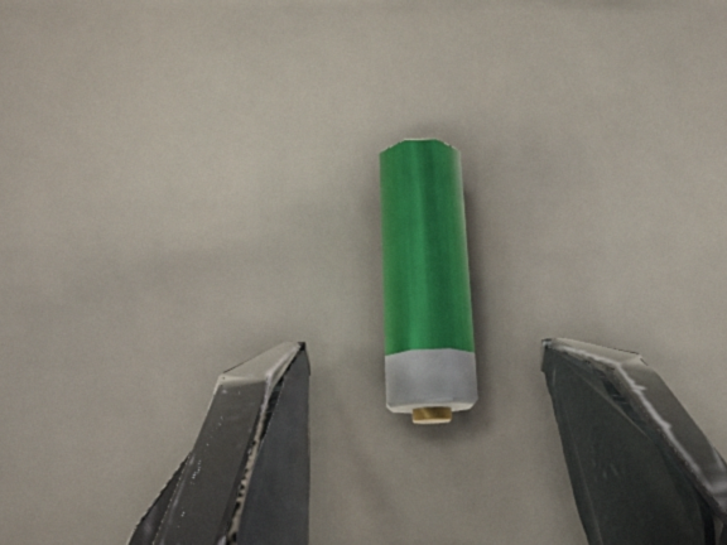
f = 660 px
(1) Find the depth of the battery at (x=442, y=337). (Unit: centimeters) A rough figure will do. Say it as you would aloud.
Solution: ten centimetres
(2) What depth does the camera see the spot at pixel (x=605, y=8) at, in centimeters? A rough figure will do. Say it as you would aloud.
Solution: thirteen centimetres
(3) Depth estimate for the spot at pixel (x=511, y=491), please. (Unit: centimeters) A rough figure will do. Say it as you would aloud.
Solution: ten centimetres
(4) Work out how far the spot at pixel (x=58, y=324) is from the camera's viewpoint. (Unit: centimeters) A rough figure will do. Say it as you would aloud.
Solution: twelve centimetres
(5) Tell me the distance between the spot at pixel (x=709, y=72) and the battery at (x=442, y=337). (Unit: centimeters) A rough figure will do. Say it as you would aloud.
Solution: eight centimetres
(6) how far apart the spot at pixel (x=605, y=8) and the spot at pixel (x=58, y=324)
(Unit: centimeters) A rough figure will do. Say it as you would aloud.
Solution: twelve centimetres
(7) How far is the spot at pixel (x=346, y=333) from me, looking through this camera, in centimeters? A rough figure will do. Say it as you would aloud.
Solution: eleven centimetres
